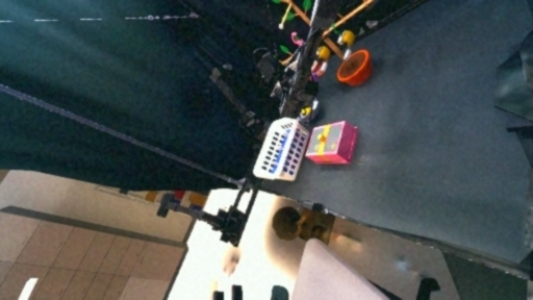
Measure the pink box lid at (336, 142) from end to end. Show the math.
Physical size ≈ 14.5 cm
Edges: (311, 136), (351, 146)
Size in the image = √((351 − 311)² + (146 − 136)²) = 41 px
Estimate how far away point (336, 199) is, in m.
0.588
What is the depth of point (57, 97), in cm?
78.3
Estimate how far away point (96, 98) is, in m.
0.829
